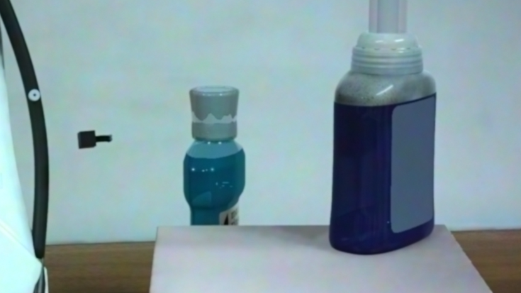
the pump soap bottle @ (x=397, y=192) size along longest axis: 107 mm
